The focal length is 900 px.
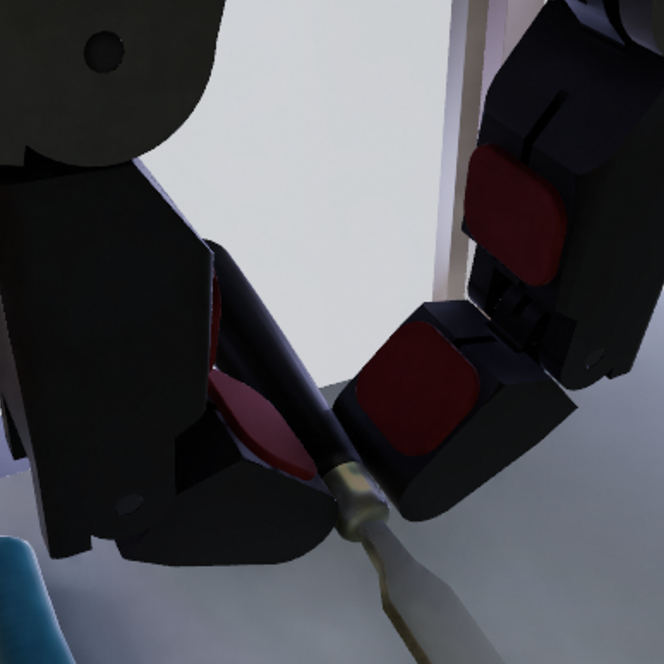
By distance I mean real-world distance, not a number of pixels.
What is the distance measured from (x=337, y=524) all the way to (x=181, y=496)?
0.06 m

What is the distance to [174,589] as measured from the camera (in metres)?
0.28

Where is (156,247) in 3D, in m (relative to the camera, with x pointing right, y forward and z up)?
(-0.030, 0.151, 0.014)

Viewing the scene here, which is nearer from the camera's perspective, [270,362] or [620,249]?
[620,249]

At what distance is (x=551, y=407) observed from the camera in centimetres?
24.7

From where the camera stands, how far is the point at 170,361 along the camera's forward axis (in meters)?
0.17

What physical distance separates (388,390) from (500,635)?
8.4cm

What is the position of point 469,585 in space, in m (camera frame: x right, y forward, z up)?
(0.043, 0.285, -0.081)

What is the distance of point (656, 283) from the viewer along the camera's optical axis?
0.23 metres

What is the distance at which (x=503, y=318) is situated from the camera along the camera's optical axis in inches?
9.87

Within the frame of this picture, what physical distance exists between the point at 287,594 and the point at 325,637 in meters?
0.02

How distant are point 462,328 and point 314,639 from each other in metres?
0.10

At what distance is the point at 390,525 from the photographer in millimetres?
312

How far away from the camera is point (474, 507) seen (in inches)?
12.68

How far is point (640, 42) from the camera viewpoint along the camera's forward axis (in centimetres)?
18.8

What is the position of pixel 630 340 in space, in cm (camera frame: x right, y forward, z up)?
(7.7, 24.3, -0.3)

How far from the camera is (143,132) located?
137mm

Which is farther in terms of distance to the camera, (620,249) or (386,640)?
(386,640)

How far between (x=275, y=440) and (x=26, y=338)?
8.1 centimetres

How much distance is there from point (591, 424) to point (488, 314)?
133 mm
